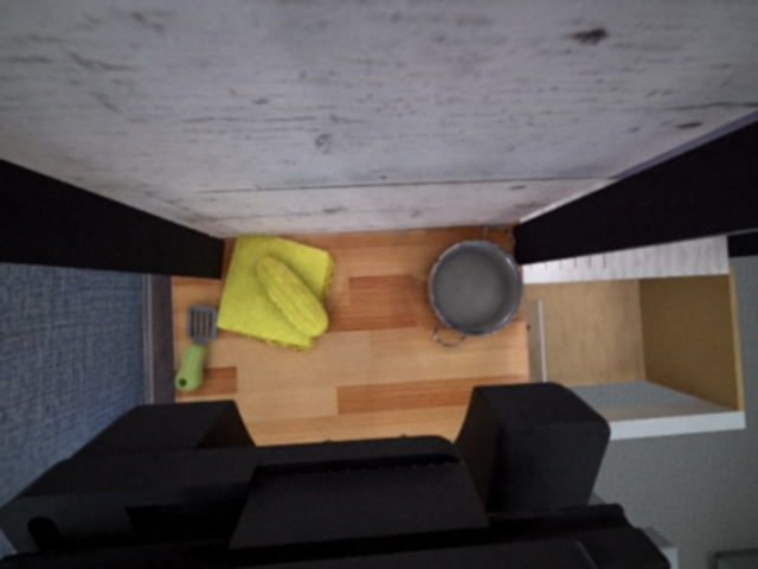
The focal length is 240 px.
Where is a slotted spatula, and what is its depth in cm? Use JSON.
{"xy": [192, 359], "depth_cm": 24.9}
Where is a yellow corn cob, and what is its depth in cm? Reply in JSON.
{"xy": [280, 291], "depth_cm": 23.6}
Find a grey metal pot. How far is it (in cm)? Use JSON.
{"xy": [466, 274], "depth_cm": 28.1}
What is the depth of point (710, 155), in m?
0.12
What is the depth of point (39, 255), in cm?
11.1
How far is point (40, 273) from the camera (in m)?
0.18
